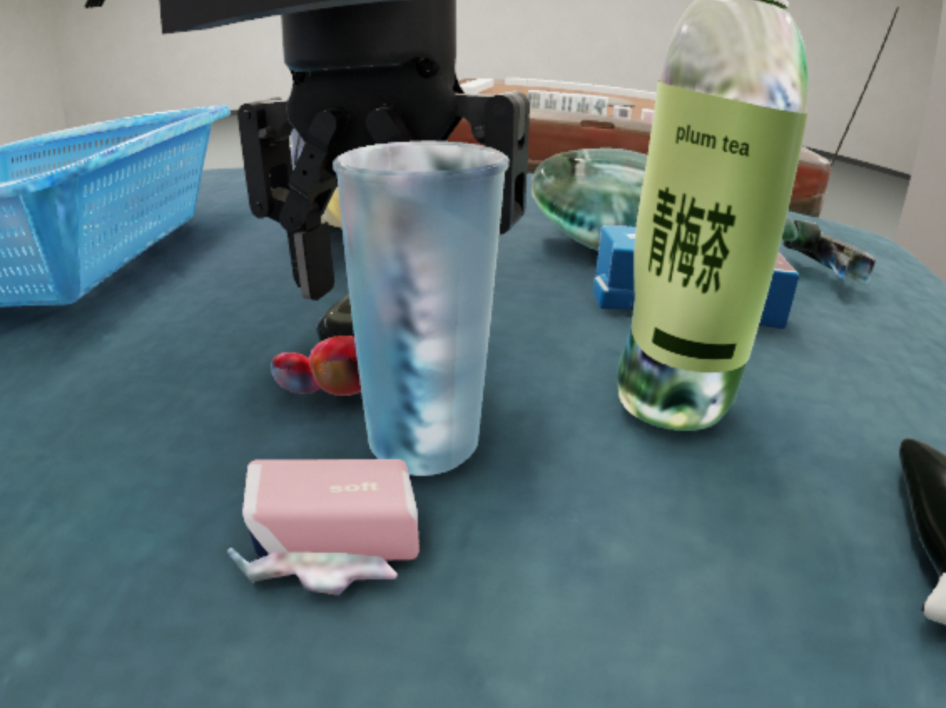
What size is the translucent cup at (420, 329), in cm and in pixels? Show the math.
Real span ~ 12.4 cm
Opposite edges: (420, 142), (420, 475)
Span in pixels = 475 - 142 = 333 px
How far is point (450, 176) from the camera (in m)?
0.160
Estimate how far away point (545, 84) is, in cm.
168.0
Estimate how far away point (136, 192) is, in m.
0.378
